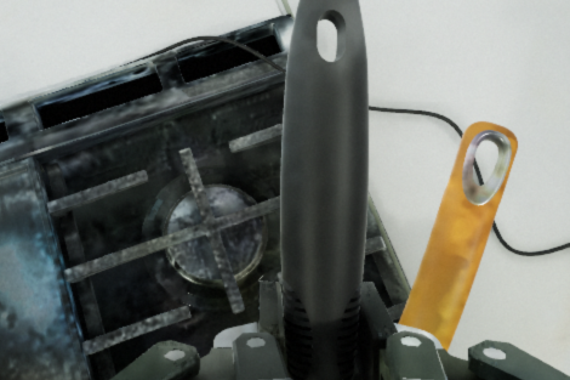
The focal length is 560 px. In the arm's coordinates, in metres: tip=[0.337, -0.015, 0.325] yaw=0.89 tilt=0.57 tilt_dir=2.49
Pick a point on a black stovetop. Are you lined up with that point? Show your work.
Black stovetop: at (98, 346)
Going straight down, the gripper lands at: (286, 346)
Gap right in the image ≈ -0.149 m
Gap up in the image ≈ -0.001 m
Image right, in the arm's axes = (cos(yaw), sin(yaw)) = (cos(0.89), sin(0.89)) = (0.629, 0.777)
Image up, in the arm's axes = (-sin(yaw), cos(yaw)) = (-0.777, 0.629)
Move = gap right × image right + gap up × image up = -0.149 × (0.629, 0.777) + (-0.001) × (-0.777, 0.629) = (-0.093, -0.116) m
Goal = tip + move = (0.337, -0.015) + (-0.093, -0.116) = (0.244, -0.131) m
Length of the move = √((-0.093)² + (-0.116)²) = 0.149 m
Lined up (within 0.02 m)? 0.149 ≥ 0.02, so no
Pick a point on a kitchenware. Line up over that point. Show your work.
Kitchenware: at (462, 215)
Going straight down, the gripper lands at: (286, 346)
Gap right in the image ≈ 0.085 m
Gap up in the image ≈ 0.056 m
Image right, in the arm's axes = (cos(yaw), sin(yaw)) = (cos(0.89), sin(0.89)) = (0.629, 0.777)
Image up, in the arm's axes = (-sin(yaw), cos(yaw)) = (-0.777, 0.629)
Move = gap right × image right + gap up × image up = 0.085 × (0.629, 0.777) + 0.056 × (-0.777, 0.629) = (0.010, 0.101) m
Goal = tip + move = (0.337, -0.015) + (0.010, 0.101) = (0.347, 0.086) m
Length of the move = √(0.010² + 0.101²) = 0.101 m
Lined up already (within 0.02 m)? 0.101 ≥ 0.02, so no
